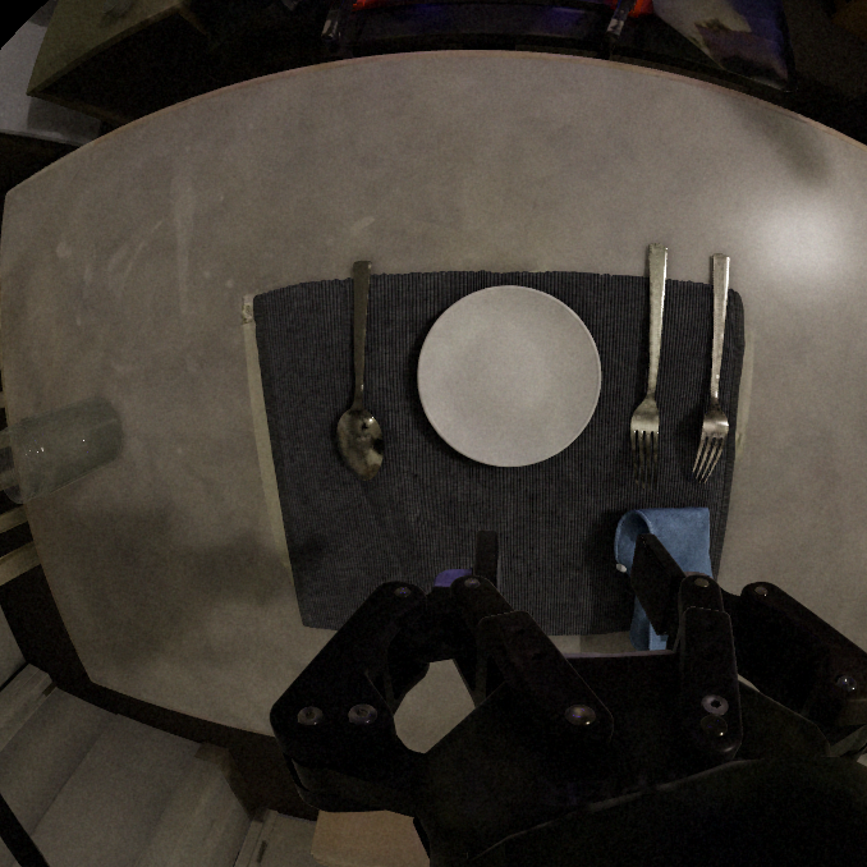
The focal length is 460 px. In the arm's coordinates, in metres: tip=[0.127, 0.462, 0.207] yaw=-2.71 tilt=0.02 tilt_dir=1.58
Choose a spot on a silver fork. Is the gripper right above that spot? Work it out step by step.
Silver fork: pixel (657, 251)
Going straight down, the gripper lands at: (530, 435)
Offset right in the picture ≈ 0.095 m
Offset up in the picture ≈ 0.156 m
Picture right, in the arm's axes = (cos(yaw), sin(yaw)) = (cos(-2.71), sin(-2.71)) = (-0.908, -0.418)
Picture up, in the arm's axes = (-sin(yaw), cos(yaw)) = (0.418, -0.908)
Move = offset right × picture right + offset up × picture up = 0.095 × (-0.908, -0.418) + 0.156 × (0.418, -0.908) = (-0.021, -0.181) m
New position = tip + move = (0.127, 0.462) + (-0.021, -0.181) = (0.106, 0.281) m
Distance to move = √((-0.021)² + (-0.181)²) = 0.182 m
Lined up (within 0.02 m)? 0.182 ≥ 0.02, so no
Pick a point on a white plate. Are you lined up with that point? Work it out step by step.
White plate: pixel (515, 357)
Going straight down, the gripper lands at: (530, 435)
Offset right in the picture ≈ -0.014 m
Offset up in the picture ≈ 0.060 m
Picture right, in the arm's axes = (cos(yaw), sin(yaw)) = (cos(-2.71), sin(-2.71)) = (-0.908, -0.418)
Picture up, in the arm's axes = (-sin(yaw), cos(yaw)) = (0.418, -0.908)
Move = offset right × picture right + offset up × picture up = -0.014 × (-0.908, -0.418) + 0.060 × (0.418, -0.908) = (0.038, -0.049) m
New position = tip + move = (0.127, 0.462) + (0.038, -0.049) = (0.165, 0.413) m
Distance to move = √(0.038² + (-0.049)²) = 0.062 m
Lined up (within 0.02 m)? 0.062 ≥ 0.02, so no
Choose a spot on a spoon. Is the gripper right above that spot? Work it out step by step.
Spoon: pixel (361, 454)
Going straight down, the gripper lands at: (530, 435)
Offset right in the picture ≈ -0.133 m
Offset up in the picture ≈ -0.017 m
Picture right, in the arm's axes = (cos(yaw), sin(yaw)) = (cos(-2.71), sin(-2.71)) = (-0.908, -0.418)
Picture up, in the arm's axes = (-sin(yaw), cos(yaw)) = (0.418, -0.908)
Move = offset right × picture right + offset up × picture up = -0.133 × (-0.908, -0.418) + (-0.017) × (0.418, -0.908) = (0.114, 0.071) m
New position = tip + move = (0.127, 0.462) + (0.114, 0.071) = (0.241, 0.533) m
Distance to move = √(0.114² + 0.071²) = 0.134 m
Lined up (within 0.02 m)? 0.134 ≥ 0.02, so no
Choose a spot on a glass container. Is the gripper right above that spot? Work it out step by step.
Glass container: pixel (49, 439)
Going straight down, the gripper lands at: (530, 435)
Offset right in the picture ≈ -0.415 m
Offset up in the picture ≈ 0.019 m
Picture right, in the arm's axes = (cos(yaw), sin(yaw)) = (cos(-2.71), sin(-2.71)) = (-0.908, -0.418)
Picture up, in the arm's axes = (-sin(yaw), cos(yaw)) = (0.418, -0.908)
Move = offset right × picture right + offset up × picture up = -0.415 × (-0.908, -0.418) + 0.019 × (0.418, -0.908) = (0.385, 0.156) m
New position = tip + move = (0.127, 0.462) + (0.385, 0.156) = (0.512, 0.618) m
Distance to move = √(0.385² + 0.156²) = 0.415 m
Lined up (within 0.02 m)? 0.415 ≥ 0.02, so no
